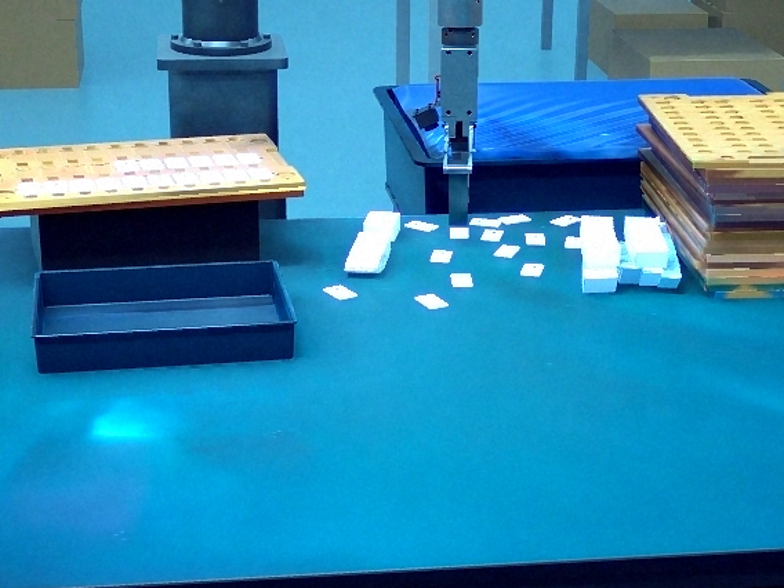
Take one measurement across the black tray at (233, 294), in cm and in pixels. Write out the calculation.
Physical size ≈ 24.8 cm
Opposite edges: (32, 323), (293, 309)
Size in pixels = √((293 - 32)² + (323 - 309)²) = 261 px
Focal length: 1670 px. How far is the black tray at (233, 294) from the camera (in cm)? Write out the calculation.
Depth = focal length · physical size / size in pixels = 1670 · 24.8 / 261 = 158.7 cm
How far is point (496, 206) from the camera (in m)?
2.15
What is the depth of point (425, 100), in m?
2.39
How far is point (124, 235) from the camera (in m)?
1.75
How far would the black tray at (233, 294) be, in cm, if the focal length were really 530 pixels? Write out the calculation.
Depth = focal length · physical size / size in pixels = 530 · 24.8 / 261 = 50.4 cm
